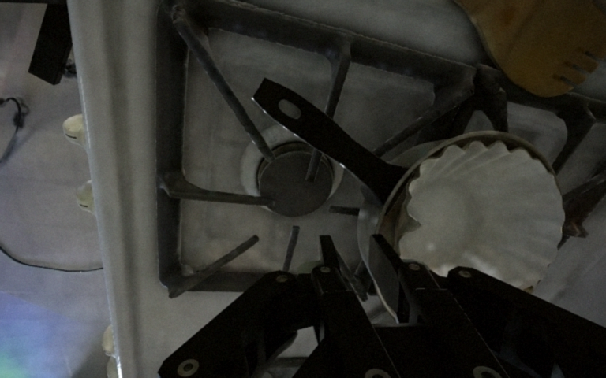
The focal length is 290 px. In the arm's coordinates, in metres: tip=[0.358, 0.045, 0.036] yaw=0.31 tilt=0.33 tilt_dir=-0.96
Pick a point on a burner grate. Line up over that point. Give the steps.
Burner grate: pixel (231, 16)
Spot straight below the gripper: (318, 166)
Offset right in the picture ≈ -0.059 m
Offset up in the picture ≈ 0.114 m
Picture right, in the arm's axes = (cos(yaw), sin(yaw)) = (cos(0.31), sin(0.31)) = (0.952, 0.305)
Picture up, in the arm's axes = (-sin(yaw), cos(yaw)) = (-0.305, 0.952)
Move = offset right * picture right + offset up * picture up = -0.059 * (0.952, 0.305) + 0.114 * (-0.305, 0.952) = (-0.091, 0.091) m
Goal = tip + move = (0.358, 0.045) + (-0.091, 0.091) = (0.267, 0.136) m
Distance to move = sqrt((-0.091)^2 + 0.091^2) = 0.129 m
Lined up already (within 0.02 m)? 0.129 >= 0.02, so no
